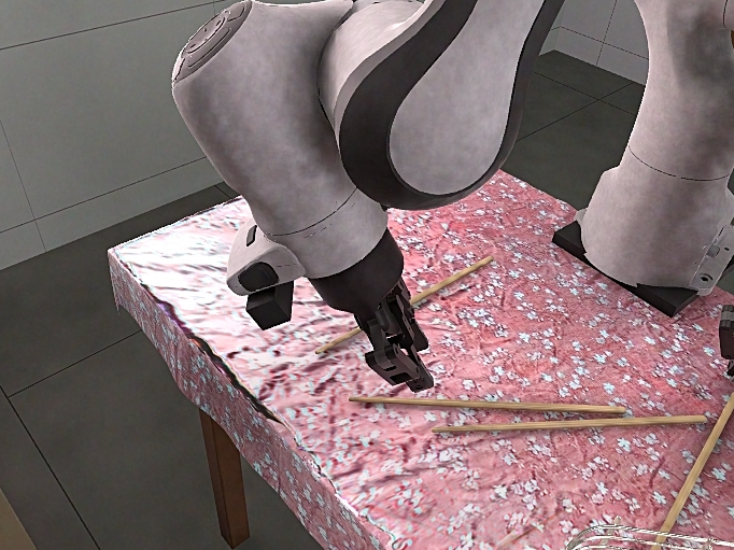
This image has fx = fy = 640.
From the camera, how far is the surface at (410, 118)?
Along the camera's viewing axis, the surface at (410, 118) is 31.5 cm out.
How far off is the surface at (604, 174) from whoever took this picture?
The scene depth at the surface at (604, 174) is 77.8 cm.
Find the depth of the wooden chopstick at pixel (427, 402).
The distance from the camera to the wooden chopstick at pixel (427, 402) is 61.0 cm.
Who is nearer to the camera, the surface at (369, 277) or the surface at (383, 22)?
Of the surface at (369, 277) and the surface at (383, 22), the lower depth value goes to the surface at (383, 22).
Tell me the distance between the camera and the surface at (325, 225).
The surface at (325, 225) lies at roughly 43.4 cm from the camera.
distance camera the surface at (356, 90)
The scene depth at the surface at (356, 90) is 32.1 cm.
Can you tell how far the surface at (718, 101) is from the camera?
The surface at (718, 101) is at a depth of 61.5 cm.
